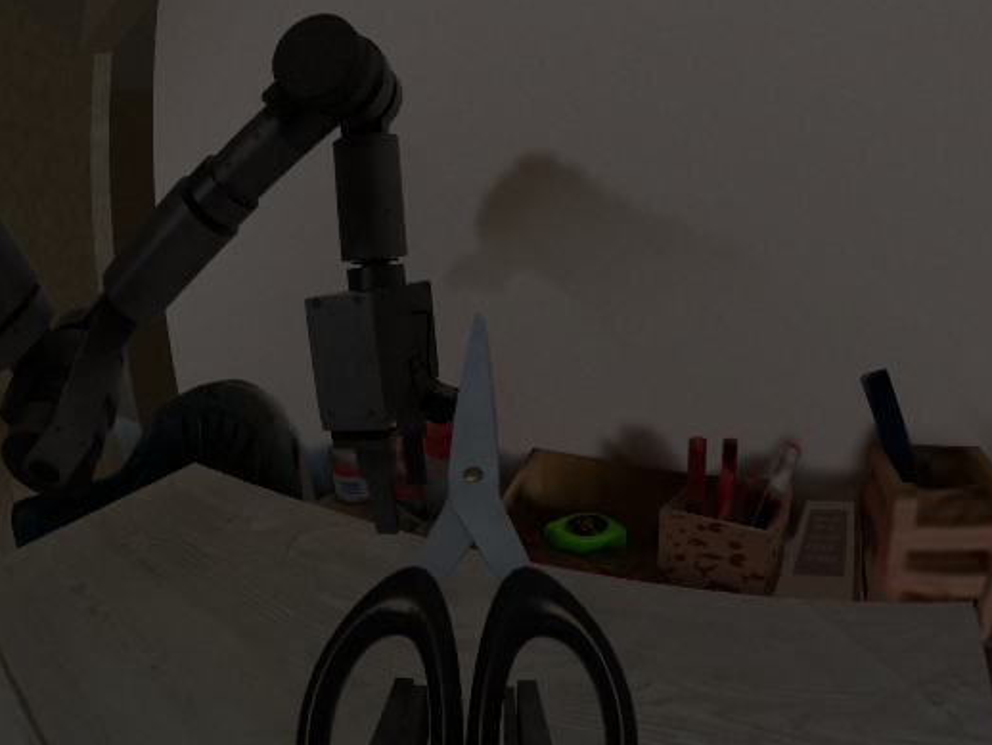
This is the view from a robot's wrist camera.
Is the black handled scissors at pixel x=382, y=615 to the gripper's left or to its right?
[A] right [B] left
B
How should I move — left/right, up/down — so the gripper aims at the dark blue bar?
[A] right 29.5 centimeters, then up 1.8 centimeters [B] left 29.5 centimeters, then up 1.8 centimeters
A
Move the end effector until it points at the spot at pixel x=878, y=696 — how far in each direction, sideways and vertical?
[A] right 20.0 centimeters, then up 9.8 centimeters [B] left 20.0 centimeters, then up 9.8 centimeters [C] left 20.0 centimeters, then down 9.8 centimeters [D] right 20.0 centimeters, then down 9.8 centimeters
D
